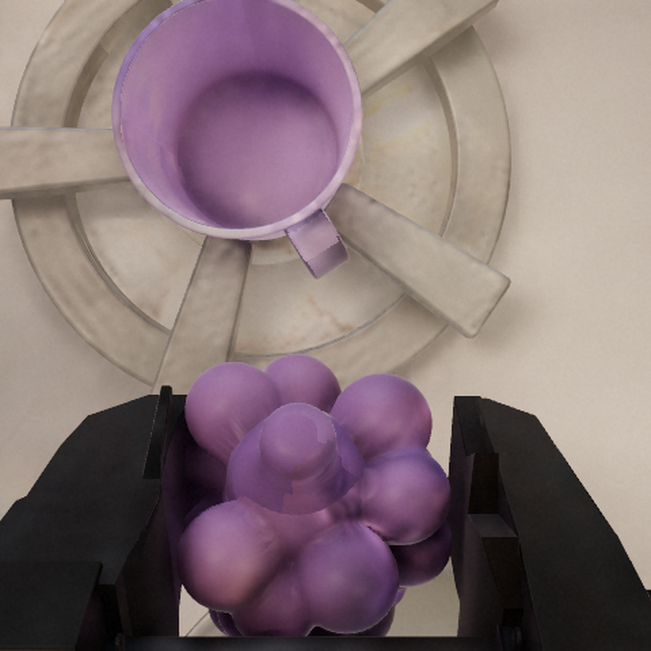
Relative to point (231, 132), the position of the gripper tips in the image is lower.
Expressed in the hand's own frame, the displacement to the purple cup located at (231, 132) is 3 cm to the left, 1 cm up and 12 cm forward.
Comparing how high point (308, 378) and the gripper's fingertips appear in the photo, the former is higher.
